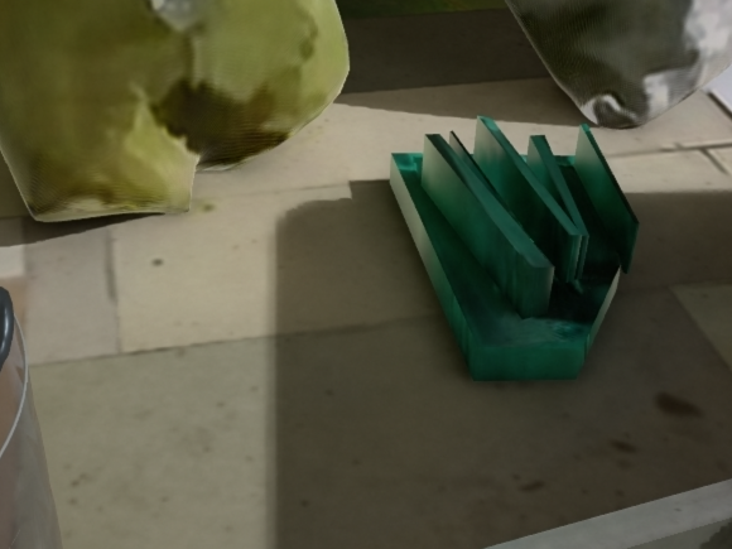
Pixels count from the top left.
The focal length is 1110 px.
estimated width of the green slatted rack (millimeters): 143
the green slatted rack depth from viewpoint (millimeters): 725
